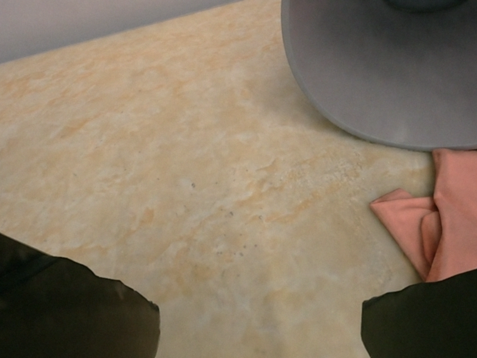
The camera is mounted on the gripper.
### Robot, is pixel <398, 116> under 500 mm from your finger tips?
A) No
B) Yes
B) Yes

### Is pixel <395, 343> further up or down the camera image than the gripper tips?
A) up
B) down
B) down

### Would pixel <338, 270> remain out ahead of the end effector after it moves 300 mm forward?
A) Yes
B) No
B) No

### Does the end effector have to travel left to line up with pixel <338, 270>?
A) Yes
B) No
B) No

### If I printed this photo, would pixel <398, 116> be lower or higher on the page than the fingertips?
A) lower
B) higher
B) higher

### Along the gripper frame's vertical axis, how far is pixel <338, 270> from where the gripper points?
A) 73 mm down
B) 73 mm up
A) 73 mm down

